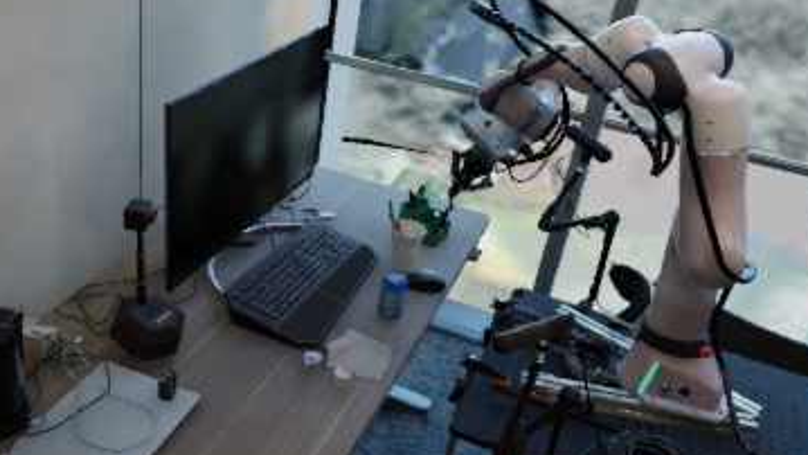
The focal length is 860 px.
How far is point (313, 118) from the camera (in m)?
2.250
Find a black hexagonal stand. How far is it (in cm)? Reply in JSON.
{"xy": [140, 334], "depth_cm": 170.1}
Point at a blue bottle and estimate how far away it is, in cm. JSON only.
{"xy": [392, 284], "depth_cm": 192.0}
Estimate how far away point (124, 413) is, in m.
1.594
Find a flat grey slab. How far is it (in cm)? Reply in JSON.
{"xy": [46, 451], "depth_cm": 149.3}
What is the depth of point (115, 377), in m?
1.679
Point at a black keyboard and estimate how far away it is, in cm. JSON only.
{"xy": [298, 280], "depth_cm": 199.4}
